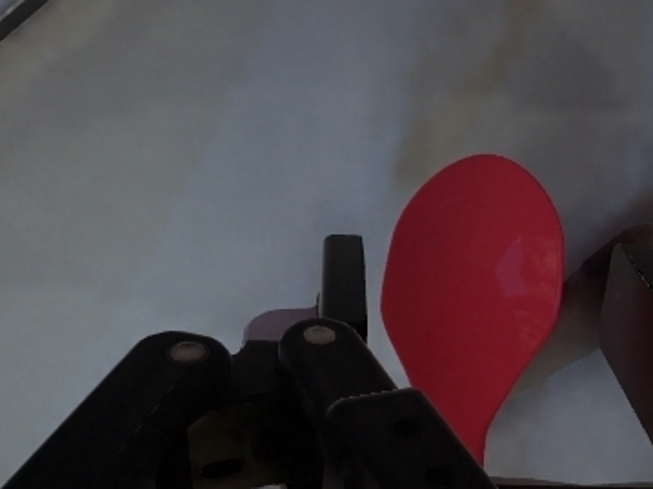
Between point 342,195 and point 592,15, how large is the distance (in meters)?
0.056

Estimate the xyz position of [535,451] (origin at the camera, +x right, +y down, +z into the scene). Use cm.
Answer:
(4.7, 4.7, 20.8)

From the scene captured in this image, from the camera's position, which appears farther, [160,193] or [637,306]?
[160,193]

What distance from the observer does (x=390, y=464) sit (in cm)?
9.7

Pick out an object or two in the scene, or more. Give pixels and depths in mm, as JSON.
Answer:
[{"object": "red spoon", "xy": [468, 339], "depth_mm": 188}]

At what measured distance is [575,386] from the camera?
0.201 meters

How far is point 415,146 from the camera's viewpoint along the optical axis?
0.585 feet

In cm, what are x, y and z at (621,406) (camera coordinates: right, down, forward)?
(6.5, 3.6, 20.3)

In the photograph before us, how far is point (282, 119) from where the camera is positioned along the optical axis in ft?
0.580

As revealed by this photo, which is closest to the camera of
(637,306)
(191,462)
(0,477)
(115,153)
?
(191,462)

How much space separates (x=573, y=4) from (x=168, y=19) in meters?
0.073

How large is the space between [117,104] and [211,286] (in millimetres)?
42

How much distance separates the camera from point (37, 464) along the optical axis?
101 millimetres

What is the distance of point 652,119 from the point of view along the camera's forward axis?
0.579ft

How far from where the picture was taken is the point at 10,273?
0.629 feet

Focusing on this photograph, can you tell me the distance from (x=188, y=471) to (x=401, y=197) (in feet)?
0.254

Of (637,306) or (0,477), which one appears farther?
(0,477)

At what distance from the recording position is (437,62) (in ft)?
0.564
